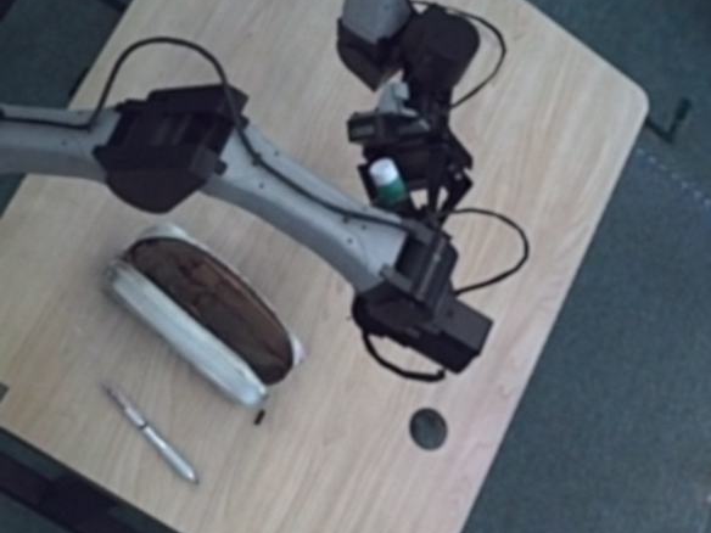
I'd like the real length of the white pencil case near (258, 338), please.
0.21 meters.
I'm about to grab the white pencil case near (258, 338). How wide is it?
0.10 meters.
